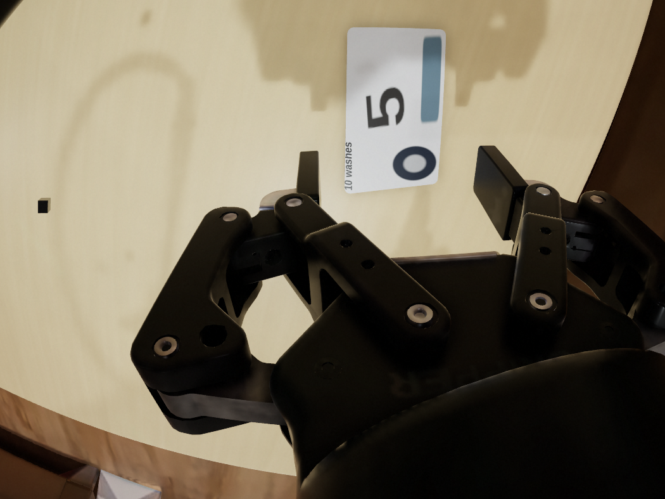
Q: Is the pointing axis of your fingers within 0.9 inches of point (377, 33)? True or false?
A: False.
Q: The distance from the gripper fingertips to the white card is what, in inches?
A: The gap is 1.7 inches.
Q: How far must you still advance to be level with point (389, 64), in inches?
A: 1.8 inches from the fingertips.
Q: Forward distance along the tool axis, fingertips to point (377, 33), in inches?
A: 1.8 inches more.
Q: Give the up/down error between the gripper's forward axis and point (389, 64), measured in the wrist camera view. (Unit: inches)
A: That's 1.3 inches up, gripper frame.
